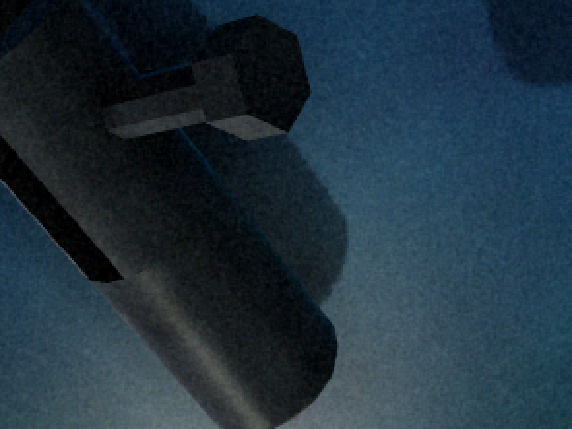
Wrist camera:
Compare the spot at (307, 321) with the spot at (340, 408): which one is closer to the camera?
spot at (307, 321)
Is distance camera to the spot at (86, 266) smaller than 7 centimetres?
no
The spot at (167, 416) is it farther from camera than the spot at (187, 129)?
yes
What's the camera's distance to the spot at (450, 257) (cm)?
17
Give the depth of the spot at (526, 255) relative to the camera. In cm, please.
17
